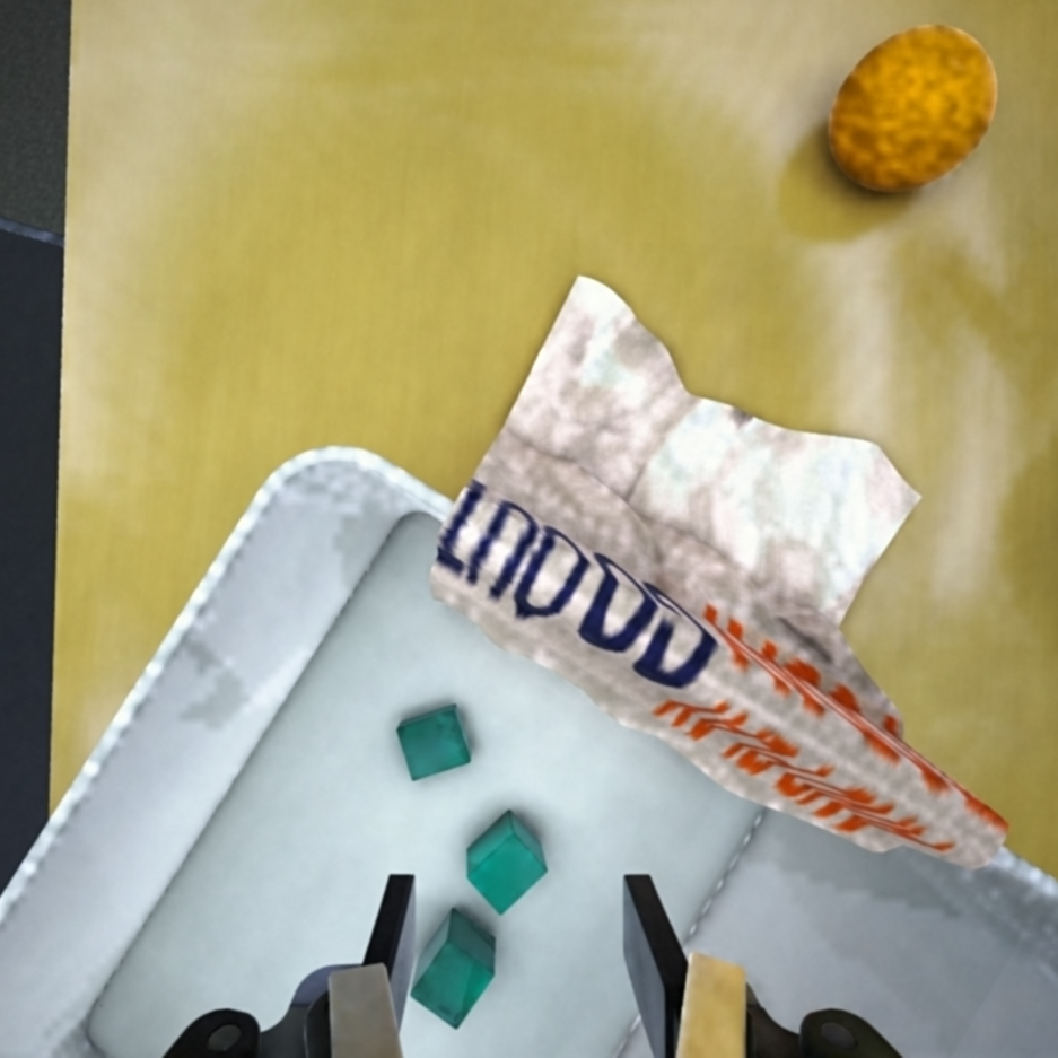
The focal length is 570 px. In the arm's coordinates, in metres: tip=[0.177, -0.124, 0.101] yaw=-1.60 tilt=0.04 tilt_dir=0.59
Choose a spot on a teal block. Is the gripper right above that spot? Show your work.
Teal block: at (442, 733)
Spot straight below the gripper: (511, 708)
Error right in the image: about -0.038 m
Error up in the image: about -0.010 m
Image right, in the arm's axes = (cos(yaw), sin(yaw)) = (cos(-1.60), sin(-1.60)) = (-0.029, -1.000)
Image up, in the arm's axes = (-sin(yaw), cos(yaw)) = (1.000, -0.029)
Move = error right * image right + error up * image up = -0.038 * (-0.029, -1.000) + (-0.010) * (1.000, -0.029) = (-0.009, 0.038) m
Goal = tip + move = (0.177, -0.124) + (-0.009, 0.038) = (0.168, -0.086) m
Length of the move = sqrt((-0.009)^2 + 0.038^2) = 0.039 m
Lined up (within 0.02 m)? 0.039 >= 0.02, so no
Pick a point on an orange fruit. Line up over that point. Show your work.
Orange fruit: at (900, 107)
Spot straight below the gripper: (511, 708)
Error right in the image: about 0.191 m
Error up in the image: about 0.309 m
Image right, in the arm's axes = (cos(yaw), sin(yaw)) = (cos(-1.60), sin(-1.60)) = (-0.029, -1.000)
Image up, in the arm's axes = (-sin(yaw), cos(yaw)) = (1.000, -0.029)
Move = error right * image right + error up * image up = 0.191 * (-0.029, -1.000) + 0.309 * (1.000, -0.029) = (0.303, -0.200) m
Goal = tip + move = (0.177, -0.124) + (0.303, -0.200) = (0.480, -0.324) m
Length of the move = sqrt(0.303^2 + (-0.200)^2) = 0.363 m
Lined up to begin with (within 0.02 m)? 0.363 >= 0.02, so no
